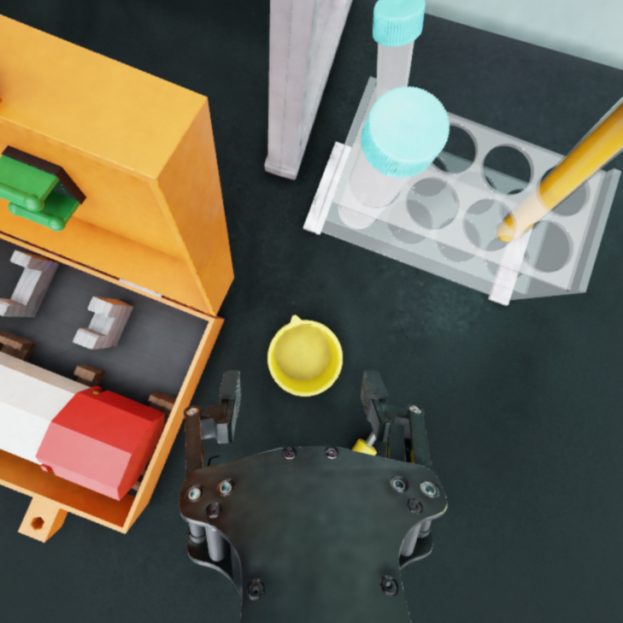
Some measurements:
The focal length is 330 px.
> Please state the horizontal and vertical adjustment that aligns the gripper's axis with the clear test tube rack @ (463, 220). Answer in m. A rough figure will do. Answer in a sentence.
In the gripper's frame, pointing the fingers straight at the clear test tube rack @ (463, 220) calls for a shift of 0.09 meters to the right and 0.08 meters up.
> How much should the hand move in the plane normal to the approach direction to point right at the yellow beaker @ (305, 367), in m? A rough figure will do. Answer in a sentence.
Aligning the claw with the yellow beaker @ (305, 367) in the end effector's frame takes 0.01 meters to the right and 0.04 meters down.
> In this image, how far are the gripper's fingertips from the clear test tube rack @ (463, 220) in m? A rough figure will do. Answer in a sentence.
The Euclidean distance from the gripper fingertips to the clear test tube rack @ (463, 220) is 0.13 meters.
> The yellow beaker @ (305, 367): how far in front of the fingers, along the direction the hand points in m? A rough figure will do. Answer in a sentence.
Moving straight along its axis, the tool tip reaches the level of the yellow beaker @ (305, 367) after 0.06 meters.
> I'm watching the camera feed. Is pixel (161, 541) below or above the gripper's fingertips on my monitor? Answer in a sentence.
Pixel (161, 541) appears below the gripper's fingertips in the frame.
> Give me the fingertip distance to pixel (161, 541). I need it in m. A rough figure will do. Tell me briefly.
Straight-line range from the fingertips to pixel (161, 541): 0.18 meters.
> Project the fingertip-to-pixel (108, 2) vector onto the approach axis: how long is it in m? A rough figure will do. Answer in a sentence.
For the fingertips to be even with pixel (108, 2), the arm must advance 0.21 meters.
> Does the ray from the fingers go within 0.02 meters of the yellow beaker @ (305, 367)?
No.
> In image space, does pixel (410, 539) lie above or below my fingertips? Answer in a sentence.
Pixel (410, 539) appears below the fingertips in the photo.
